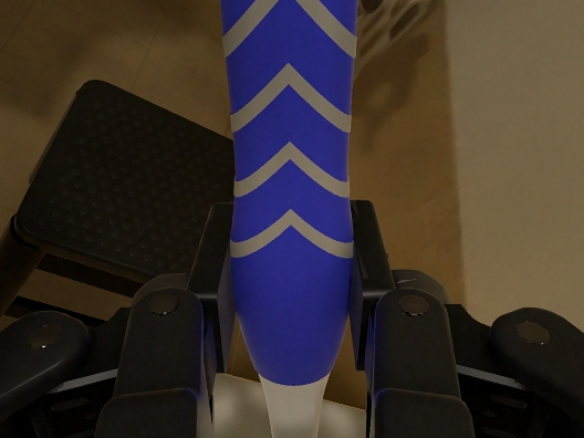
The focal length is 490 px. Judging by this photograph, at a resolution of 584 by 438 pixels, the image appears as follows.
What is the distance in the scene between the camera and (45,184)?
65.9 centimetres

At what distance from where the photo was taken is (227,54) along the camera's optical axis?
8.1 cm

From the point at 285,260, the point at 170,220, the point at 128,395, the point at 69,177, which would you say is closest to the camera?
the point at 128,395

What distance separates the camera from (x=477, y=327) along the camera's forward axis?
0.088 m

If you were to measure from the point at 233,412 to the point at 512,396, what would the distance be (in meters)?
0.270

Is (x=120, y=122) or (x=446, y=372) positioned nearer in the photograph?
(x=446, y=372)

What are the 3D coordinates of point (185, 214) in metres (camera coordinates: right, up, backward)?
(-0.161, 0.008, -0.748)

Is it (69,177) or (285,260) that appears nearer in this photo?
(285,260)

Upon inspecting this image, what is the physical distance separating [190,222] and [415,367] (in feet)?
2.284

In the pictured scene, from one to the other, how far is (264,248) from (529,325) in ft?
0.164

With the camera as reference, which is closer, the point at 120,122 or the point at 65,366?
the point at 65,366

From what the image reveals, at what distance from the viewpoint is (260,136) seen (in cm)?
8.7

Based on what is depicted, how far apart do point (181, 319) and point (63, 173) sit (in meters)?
0.668

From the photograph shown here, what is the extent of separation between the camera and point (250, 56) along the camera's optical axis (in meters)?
0.078

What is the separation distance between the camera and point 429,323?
8.1 cm

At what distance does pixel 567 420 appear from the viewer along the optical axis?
0.269 ft

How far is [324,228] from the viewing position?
0.099 meters

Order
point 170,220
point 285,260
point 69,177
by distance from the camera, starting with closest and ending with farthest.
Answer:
point 285,260
point 69,177
point 170,220

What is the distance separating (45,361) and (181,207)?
2.254 ft

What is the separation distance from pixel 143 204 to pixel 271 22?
0.681m

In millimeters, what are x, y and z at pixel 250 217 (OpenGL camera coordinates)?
(-8, 0, -99)

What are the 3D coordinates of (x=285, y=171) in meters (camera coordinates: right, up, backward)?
(-0.001, 0.009, -0.091)

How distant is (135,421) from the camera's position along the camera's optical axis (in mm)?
62
